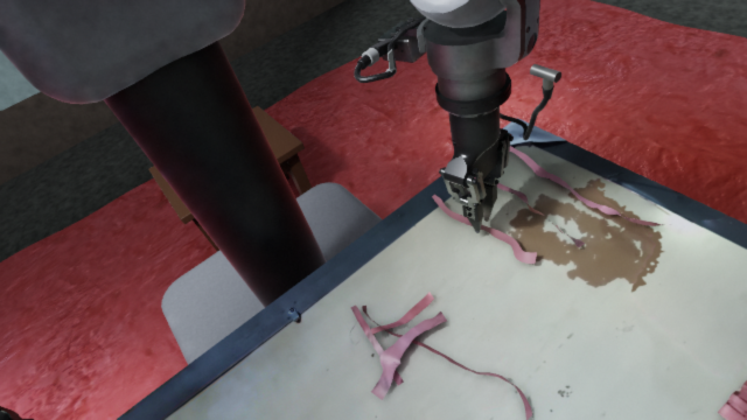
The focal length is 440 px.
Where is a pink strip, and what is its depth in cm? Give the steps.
Location: (419, 306)
Endpoints: (380, 331), (434, 297)
Span in pixels = sqrt((434 - 380)^2 + (331 - 297)^2) = 64 px
Real span ≈ 7.2 cm
Distance = focal length * real span / span in pixels = 440 * 7.2 / 64 = 49.5 cm
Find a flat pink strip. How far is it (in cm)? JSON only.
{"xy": [357, 316], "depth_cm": 50.8}
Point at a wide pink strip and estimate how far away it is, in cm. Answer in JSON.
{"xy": [393, 354], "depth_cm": 46.2}
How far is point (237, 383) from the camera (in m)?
0.487
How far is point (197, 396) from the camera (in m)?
0.486
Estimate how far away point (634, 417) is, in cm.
39.1
